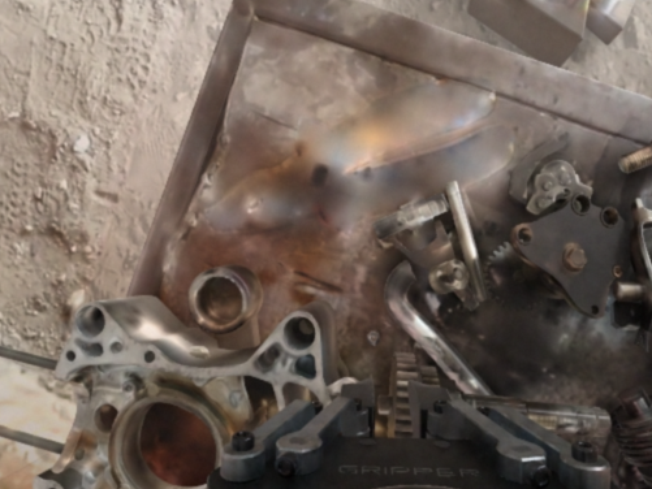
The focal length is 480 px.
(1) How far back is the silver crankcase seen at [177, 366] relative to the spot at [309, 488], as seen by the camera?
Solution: 162 millimetres
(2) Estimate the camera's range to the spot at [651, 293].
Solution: 259 millimetres
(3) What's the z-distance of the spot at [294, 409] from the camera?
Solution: 137 millimetres
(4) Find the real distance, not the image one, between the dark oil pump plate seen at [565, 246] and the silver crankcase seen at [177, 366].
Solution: 228 millimetres
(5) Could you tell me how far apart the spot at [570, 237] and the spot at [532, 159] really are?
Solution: 55 millimetres
